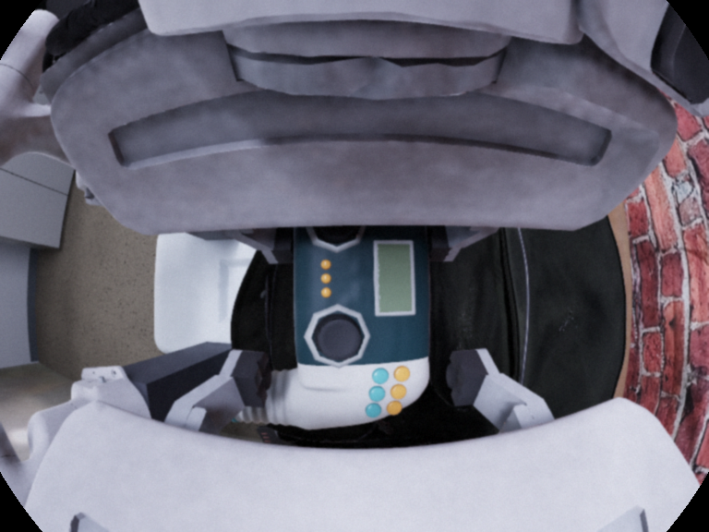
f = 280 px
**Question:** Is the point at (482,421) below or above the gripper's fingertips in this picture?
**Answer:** Below.

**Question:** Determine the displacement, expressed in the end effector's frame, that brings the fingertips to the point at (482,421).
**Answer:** Right: 13.4 cm, then down: 17.1 cm, then forward: 7.1 cm.

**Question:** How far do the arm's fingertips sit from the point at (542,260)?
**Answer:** 23.4 cm.

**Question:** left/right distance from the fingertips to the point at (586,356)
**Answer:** Right: 24.1 cm.

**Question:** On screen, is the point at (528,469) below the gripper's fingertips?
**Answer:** Yes.

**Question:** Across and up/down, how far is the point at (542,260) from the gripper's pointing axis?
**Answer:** Right: 18.8 cm, then down: 1.4 cm.

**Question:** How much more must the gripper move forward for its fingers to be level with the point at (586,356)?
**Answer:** 7.1 cm.

